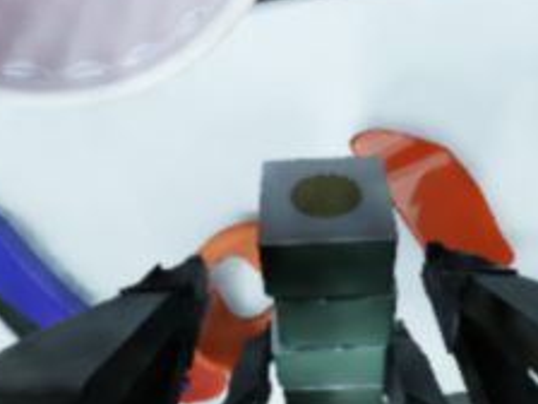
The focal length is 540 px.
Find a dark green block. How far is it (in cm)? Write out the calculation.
Location: (303, 316)
Opposite edges: (278, 327), (396, 308)
Apparent size = sqrt((396 - 278)**2 + (327 - 308)**2) = 120 px
Actual size ~ 3.5 cm
Depth = focal length * actual size / apparent size = 540 * 3.5 / 120 = 15.8 cm
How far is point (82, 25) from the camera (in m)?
0.117
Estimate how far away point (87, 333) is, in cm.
9.8
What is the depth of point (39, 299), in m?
0.278
